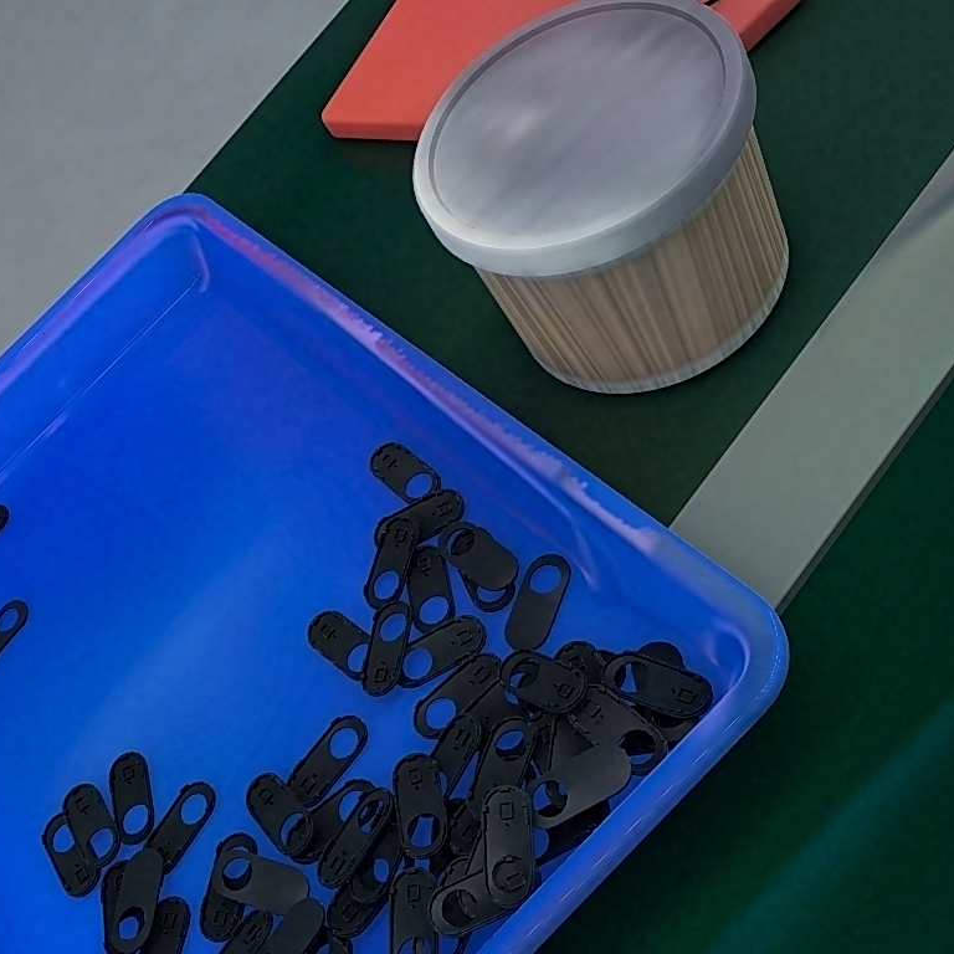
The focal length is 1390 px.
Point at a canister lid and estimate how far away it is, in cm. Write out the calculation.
Pixel: (523, 172)
Edges: (424, 214), (746, 53)
Apparent size = sqrt((746 - 424)^2 + (214 - 53)^2) = 360 px
Physical size ≈ 9.9 cm
Distance from the camera = focal length * physical size / apparent size = 1390 * 9.9 / 360 = 38.2 cm
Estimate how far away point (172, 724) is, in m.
0.457
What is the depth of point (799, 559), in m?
0.386
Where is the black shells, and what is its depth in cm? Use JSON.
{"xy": [478, 670], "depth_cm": 41.0}
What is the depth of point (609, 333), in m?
0.414
